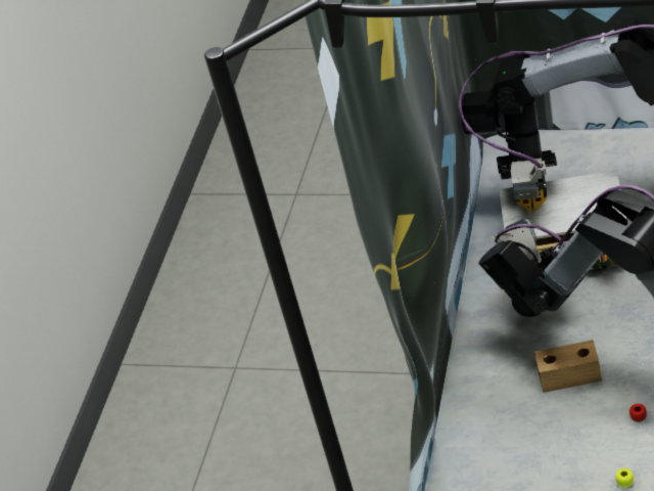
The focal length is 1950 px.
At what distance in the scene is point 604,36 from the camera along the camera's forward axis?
10.600 feet

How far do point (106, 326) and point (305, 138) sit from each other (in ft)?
2.79

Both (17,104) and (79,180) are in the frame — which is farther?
(79,180)

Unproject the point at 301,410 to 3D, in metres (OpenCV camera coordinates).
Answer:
(-0.056, 0.371, 4.379)

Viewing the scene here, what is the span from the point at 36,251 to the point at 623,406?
1.50 m

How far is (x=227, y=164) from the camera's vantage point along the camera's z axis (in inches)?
200.02

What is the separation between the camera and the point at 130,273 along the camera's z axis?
467.8cm

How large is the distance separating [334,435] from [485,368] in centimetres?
58.8

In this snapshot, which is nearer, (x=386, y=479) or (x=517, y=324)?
(x=517, y=324)

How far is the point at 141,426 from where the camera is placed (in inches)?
174.98

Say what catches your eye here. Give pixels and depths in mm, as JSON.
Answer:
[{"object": "wooden block", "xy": [565, 373], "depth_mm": 3242}]

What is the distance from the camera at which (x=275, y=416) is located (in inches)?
172.50

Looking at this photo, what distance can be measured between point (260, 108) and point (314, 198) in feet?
1.41

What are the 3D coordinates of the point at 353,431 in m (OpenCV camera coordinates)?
(0.057, 0.409, 4.302)

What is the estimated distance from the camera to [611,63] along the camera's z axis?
3227 mm

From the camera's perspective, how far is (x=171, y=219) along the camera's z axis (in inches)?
192.80

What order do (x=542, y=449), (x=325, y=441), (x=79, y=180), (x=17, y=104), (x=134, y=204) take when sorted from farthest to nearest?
(x=134, y=204) → (x=79, y=180) → (x=17, y=104) → (x=542, y=449) → (x=325, y=441)

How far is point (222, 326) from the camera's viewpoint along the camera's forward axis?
4.63m
